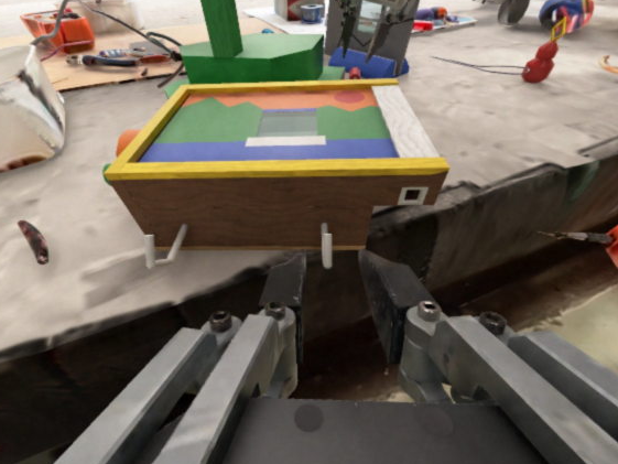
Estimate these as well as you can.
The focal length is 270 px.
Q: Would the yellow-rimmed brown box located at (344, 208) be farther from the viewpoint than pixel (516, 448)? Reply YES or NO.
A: YES.
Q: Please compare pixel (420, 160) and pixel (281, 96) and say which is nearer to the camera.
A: pixel (420, 160)
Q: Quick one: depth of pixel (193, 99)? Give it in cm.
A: 22.4
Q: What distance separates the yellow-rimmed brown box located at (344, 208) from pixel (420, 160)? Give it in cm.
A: 4.7
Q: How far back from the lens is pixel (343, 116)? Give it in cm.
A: 19.6
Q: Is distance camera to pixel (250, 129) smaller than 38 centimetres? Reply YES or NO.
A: YES.
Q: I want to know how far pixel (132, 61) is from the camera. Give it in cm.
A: 44.5
